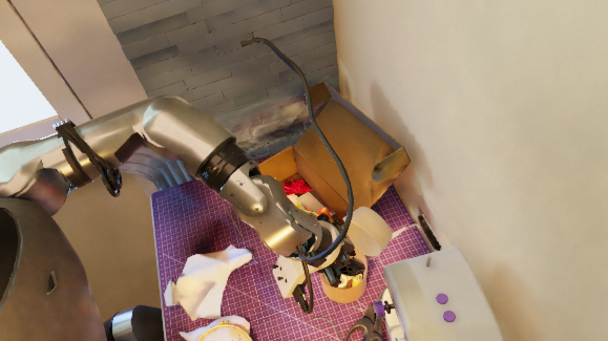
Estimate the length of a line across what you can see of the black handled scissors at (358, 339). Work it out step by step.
Real span ≈ 5.5 cm
Edges: (343, 339), (382, 339)
Apparent span = 382 − 343 = 39 px
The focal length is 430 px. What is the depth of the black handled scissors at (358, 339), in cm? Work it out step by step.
Depth = focal length × real span ÷ apparent span = 430 × 5.5 ÷ 39 = 60.6 cm
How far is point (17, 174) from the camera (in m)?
0.472
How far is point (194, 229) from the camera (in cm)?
81.9
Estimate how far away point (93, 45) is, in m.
0.764
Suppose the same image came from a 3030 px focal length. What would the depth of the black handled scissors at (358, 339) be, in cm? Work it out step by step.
Depth = focal length × real span ÷ apparent span = 3030 × 5.5 ÷ 39 = 427.3 cm
